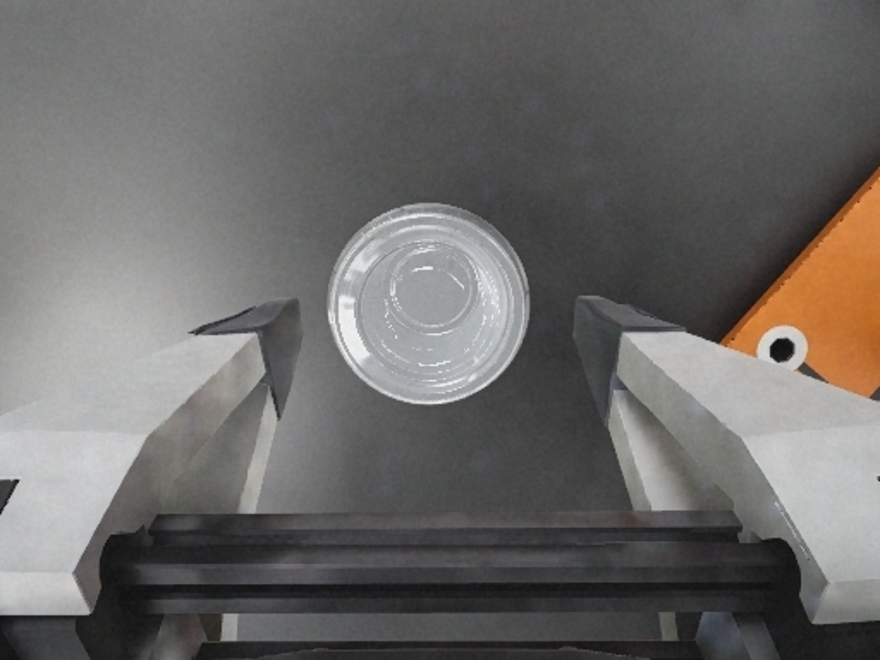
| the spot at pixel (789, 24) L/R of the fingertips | Right |
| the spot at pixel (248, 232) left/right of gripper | Left |
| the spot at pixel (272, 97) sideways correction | Left by 0.043 m |
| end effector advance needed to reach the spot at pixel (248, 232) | 0.038 m |
